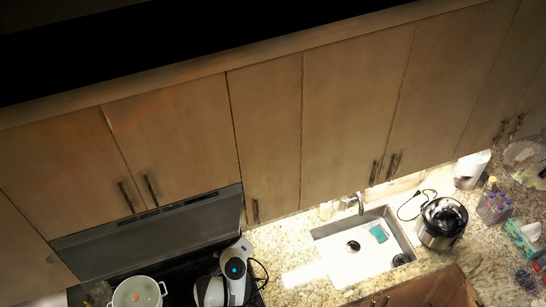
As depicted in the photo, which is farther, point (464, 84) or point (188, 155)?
point (464, 84)

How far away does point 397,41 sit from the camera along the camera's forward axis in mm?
1654

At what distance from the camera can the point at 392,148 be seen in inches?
85.84

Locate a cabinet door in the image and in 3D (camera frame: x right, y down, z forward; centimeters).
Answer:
(352,71), at (27.4, -28.4, 169.2)

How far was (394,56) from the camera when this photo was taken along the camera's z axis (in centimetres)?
170.9

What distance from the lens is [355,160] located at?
7.054 ft

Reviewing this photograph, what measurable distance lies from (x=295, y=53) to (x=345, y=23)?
179 mm

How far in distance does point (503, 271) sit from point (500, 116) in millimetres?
961

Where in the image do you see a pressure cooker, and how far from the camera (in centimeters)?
(441, 213), 268.1 centimeters

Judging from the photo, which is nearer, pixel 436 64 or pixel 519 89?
pixel 436 64

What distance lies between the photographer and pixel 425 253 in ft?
9.207

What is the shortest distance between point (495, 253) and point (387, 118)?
1.343 m

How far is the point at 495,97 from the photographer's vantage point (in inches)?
84.61

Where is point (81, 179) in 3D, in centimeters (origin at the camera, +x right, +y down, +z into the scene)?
(-64.4, 8.7, 164.5)

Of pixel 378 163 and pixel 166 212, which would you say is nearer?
pixel 166 212

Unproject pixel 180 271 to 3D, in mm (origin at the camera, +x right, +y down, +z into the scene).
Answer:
(-515, 657, 2718)

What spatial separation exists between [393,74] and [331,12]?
1.313 ft

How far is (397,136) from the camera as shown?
83.28 inches

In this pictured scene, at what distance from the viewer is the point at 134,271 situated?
8.636ft

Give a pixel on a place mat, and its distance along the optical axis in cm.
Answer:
[523,175], 294.9 cm
